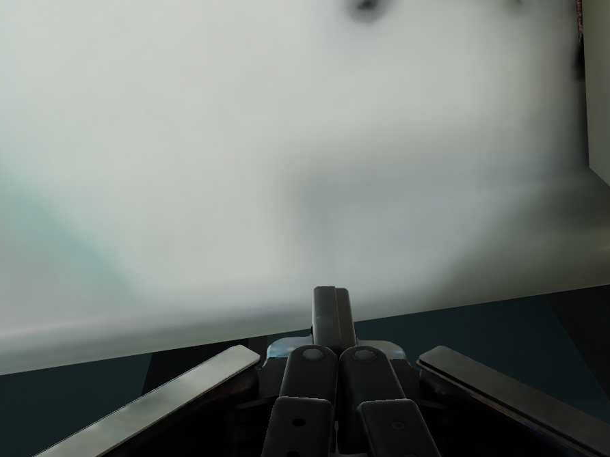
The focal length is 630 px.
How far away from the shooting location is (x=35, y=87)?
34.9 centimetres

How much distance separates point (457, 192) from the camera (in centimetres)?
38.8

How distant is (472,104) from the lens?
362 mm

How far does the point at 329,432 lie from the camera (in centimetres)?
11.8

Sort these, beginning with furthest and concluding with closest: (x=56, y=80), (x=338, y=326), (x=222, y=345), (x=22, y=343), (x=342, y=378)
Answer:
1. (x=222, y=345)
2. (x=22, y=343)
3. (x=56, y=80)
4. (x=338, y=326)
5. (x=342, y=378)

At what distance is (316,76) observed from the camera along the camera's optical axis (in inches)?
13.82

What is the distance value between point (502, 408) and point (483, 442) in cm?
1.6

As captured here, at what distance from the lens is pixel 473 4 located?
1.100 feet

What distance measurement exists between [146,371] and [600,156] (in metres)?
1.336

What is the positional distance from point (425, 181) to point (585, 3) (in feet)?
0.417

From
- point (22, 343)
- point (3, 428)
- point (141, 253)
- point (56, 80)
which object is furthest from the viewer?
point (3, 428)

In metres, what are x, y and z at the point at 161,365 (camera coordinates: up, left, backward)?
(-0.151, 0.158, -0.690)

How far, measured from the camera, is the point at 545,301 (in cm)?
144.2

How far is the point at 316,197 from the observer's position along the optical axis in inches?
15.24

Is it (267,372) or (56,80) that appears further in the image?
(56,80)

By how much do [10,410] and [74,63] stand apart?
1459 millimetres

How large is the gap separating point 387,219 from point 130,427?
0.291 metres

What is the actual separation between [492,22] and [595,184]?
4.87 inches

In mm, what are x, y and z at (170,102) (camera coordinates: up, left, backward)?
(72, 76, -355)

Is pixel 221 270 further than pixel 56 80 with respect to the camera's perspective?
Yes

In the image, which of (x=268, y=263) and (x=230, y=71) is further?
(x=268, y=263)

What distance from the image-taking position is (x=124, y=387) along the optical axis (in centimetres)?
152.9

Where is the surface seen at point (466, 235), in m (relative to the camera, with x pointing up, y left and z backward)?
(-0.004, -0.103, -0.403)
